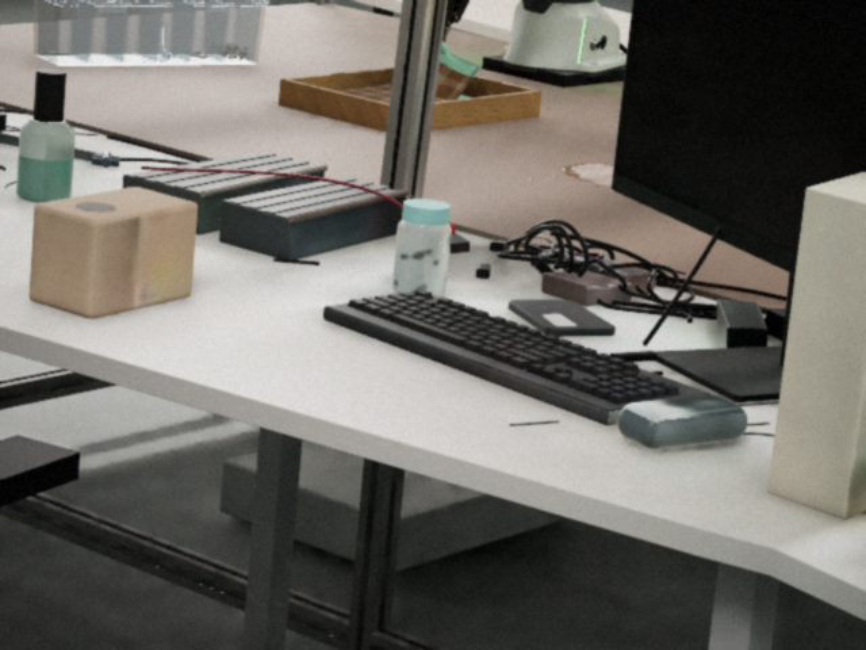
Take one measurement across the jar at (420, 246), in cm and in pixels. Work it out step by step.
Actual size ≈ 5.9 cm
Edges: (396, 244), (450, 250)
Size in the image = √((450 − 396)² + (250 − 244)²) = 54 px
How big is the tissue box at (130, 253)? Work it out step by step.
Actual size ≈ 17.6 cm
Edges: (32, 248), (193, 257)
Size in the image = √((193 − 32)² + (257 − 248)²) = 161 px
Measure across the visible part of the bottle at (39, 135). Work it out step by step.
Actual size ≈ 6.7 cm
Edges: (18, 134), (75, 137)
Size in the image = √((75 − 18)² + (137 − 134)²) = 57 px
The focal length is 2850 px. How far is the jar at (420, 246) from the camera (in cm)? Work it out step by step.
Distance from the camera = focal length × actual size / size in the image = 2850 × 5.9 / 54 = 311.4 cm
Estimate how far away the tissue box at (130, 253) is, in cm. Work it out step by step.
Distance from the camera = focal length × actual size / size in the image = 2850 × 17.6 / 161 = 311.6 cm
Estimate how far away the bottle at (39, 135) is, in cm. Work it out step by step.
Distance from the camera = focal length × actual size / size in the image = 2850 × 6.7 / 57 = 335.0 cm
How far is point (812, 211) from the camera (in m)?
2.47
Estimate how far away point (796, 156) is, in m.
2.76
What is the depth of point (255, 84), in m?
4.29
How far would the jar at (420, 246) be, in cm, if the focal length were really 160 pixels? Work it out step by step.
Distance from the camera = focal length × actual size / size in the image = 160 × 5.9 / 54 = 17.5 cm
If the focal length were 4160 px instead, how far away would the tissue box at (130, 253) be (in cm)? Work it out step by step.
Distance from the camera = focal length × actual size / size in the image = 4160 × 17.6 / 161 = 454.8 cm
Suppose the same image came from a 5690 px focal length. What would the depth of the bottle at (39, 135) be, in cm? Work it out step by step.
Distance from the camera = focal length × actual size / size in the image = 5690 × 6.7 / 57 = 668.8 cm
